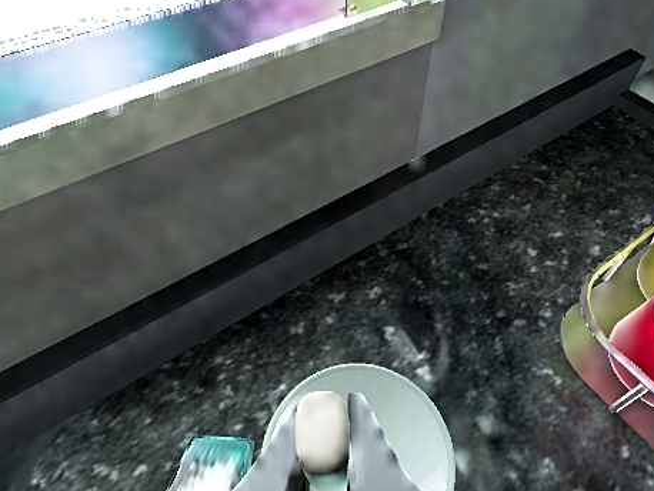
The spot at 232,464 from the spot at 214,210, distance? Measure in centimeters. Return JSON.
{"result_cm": 15.2}
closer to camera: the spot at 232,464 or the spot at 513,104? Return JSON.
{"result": "spot at 232,464"}
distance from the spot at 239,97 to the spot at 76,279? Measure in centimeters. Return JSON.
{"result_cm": 13.9}
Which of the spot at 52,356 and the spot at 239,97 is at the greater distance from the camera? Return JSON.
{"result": "spot at 52,356"}
